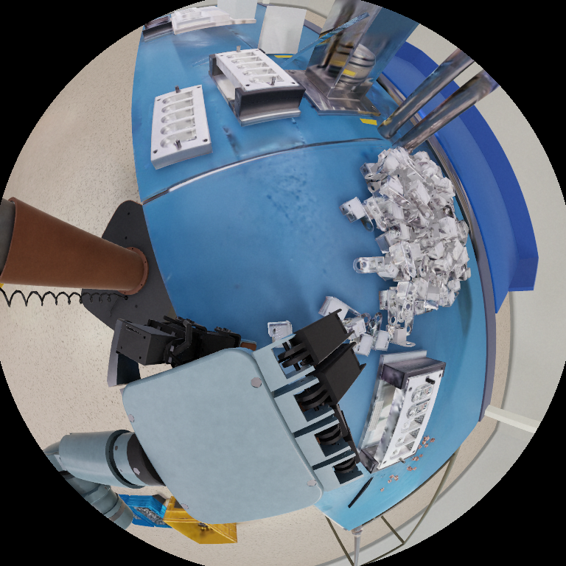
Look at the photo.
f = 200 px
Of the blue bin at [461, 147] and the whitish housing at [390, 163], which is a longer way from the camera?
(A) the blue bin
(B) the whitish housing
A
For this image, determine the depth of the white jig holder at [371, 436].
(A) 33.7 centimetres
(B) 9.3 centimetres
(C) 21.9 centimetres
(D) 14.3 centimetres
C
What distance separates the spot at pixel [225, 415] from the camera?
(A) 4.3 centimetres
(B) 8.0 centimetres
B
